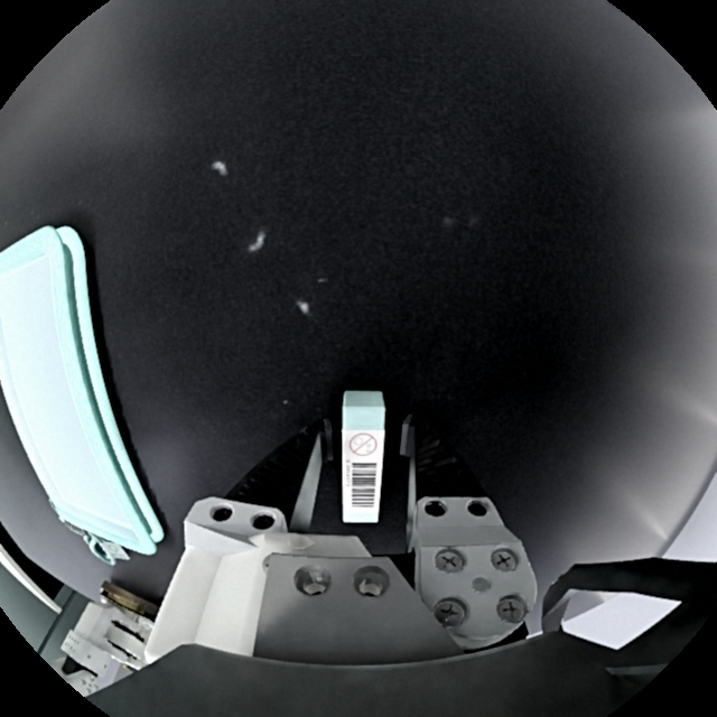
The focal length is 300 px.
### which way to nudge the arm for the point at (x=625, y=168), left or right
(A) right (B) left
(A)

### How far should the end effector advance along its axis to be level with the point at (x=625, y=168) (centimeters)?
0.9cm

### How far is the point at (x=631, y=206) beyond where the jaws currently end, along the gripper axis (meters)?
0.008m

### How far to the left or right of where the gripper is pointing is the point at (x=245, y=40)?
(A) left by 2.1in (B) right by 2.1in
(A)

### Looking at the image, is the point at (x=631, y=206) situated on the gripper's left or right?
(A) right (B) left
(A)

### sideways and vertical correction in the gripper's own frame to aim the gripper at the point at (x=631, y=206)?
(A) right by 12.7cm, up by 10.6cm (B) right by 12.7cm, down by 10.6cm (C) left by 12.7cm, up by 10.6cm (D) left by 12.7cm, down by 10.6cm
(A)

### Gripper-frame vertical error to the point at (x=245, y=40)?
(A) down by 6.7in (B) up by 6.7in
(B)

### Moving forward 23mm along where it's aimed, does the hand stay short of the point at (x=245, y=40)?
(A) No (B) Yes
(A)

